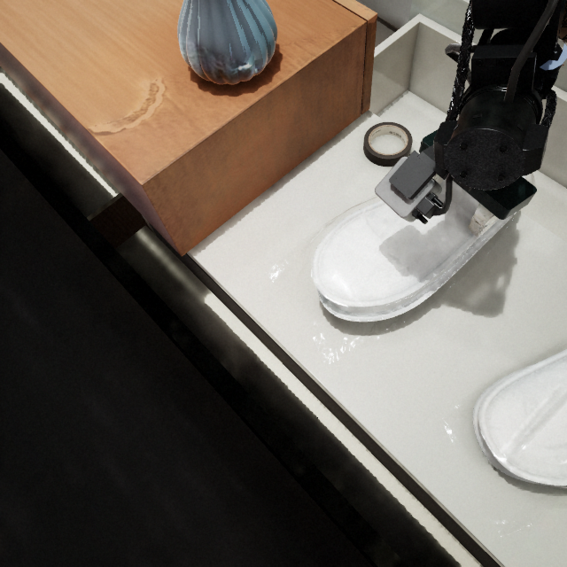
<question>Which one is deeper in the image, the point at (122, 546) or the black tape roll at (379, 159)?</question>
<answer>the point at (122, 546)</answer>
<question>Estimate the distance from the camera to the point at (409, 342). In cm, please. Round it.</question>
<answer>55 cm</answer>
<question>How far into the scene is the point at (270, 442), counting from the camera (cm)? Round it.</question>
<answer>51 cm</answer>
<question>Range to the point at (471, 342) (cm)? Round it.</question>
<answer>54 cm</answer>
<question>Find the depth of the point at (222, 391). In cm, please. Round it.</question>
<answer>54 cm</answer>
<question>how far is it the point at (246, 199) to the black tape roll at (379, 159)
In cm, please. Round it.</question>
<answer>18 cm</answer>
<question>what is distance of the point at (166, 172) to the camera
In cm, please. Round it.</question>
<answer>50 cm</answer>
